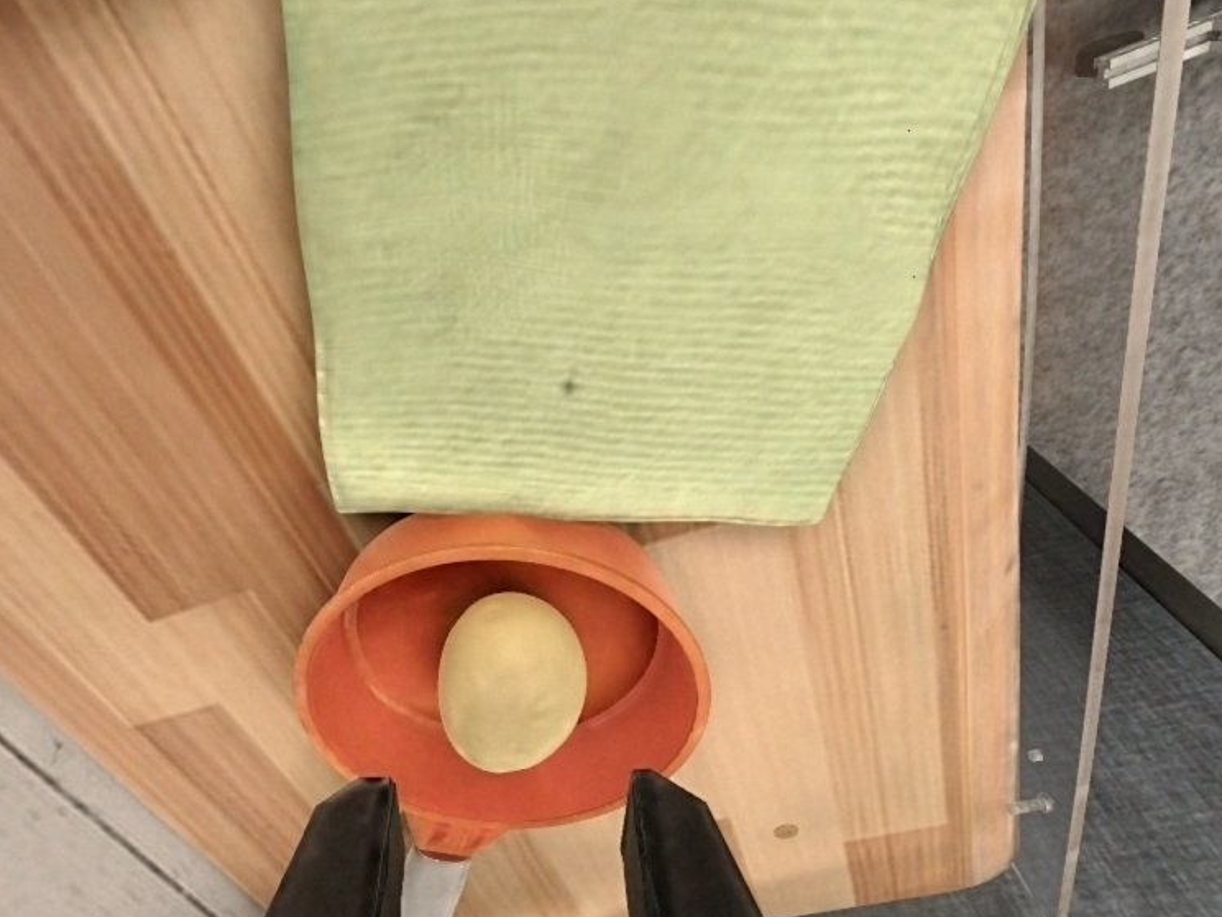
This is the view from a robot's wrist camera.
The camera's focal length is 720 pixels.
From the image, the width of the yellow potato is estimated at 0.031 m.
Seen from the camera, the yellow potato lies at a depth of 0.140 m.
